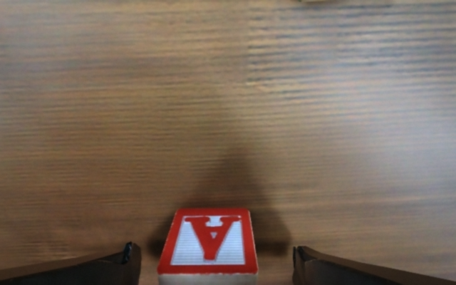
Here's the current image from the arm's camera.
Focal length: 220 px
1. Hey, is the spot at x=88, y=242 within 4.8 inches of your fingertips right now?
yes
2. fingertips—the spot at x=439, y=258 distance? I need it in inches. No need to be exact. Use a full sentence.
The gap between the jaw tips and the spot at x=439, y=258 is about 4 inches.
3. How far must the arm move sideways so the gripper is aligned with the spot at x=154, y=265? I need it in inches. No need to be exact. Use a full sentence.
The sideways correction needed to align the end effector with the spot at x=154, y=265 is 1 inch left.
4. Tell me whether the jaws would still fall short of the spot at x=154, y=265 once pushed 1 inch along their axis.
no
